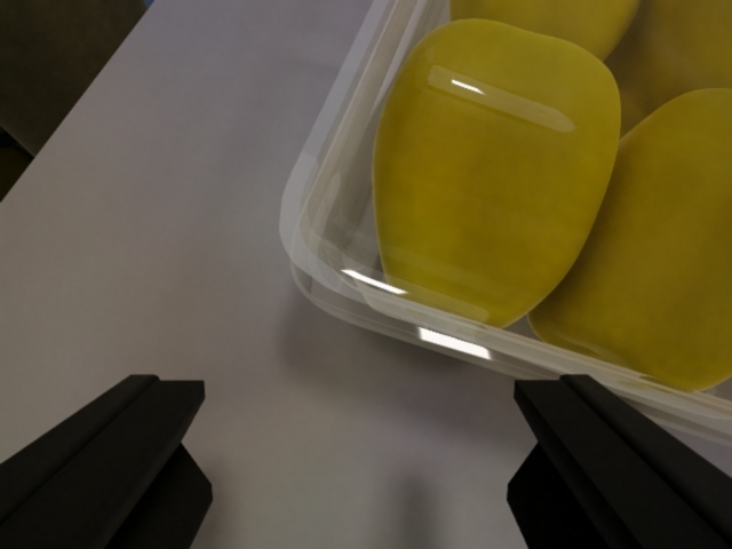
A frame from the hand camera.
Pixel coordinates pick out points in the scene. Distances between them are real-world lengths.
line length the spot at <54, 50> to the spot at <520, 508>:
15.0 inches.
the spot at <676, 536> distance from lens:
1.6 inches.
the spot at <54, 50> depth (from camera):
12.0 inches.
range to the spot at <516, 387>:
2.8 inches.
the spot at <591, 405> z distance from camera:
2.5 inches.
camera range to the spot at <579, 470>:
2.0 inches.
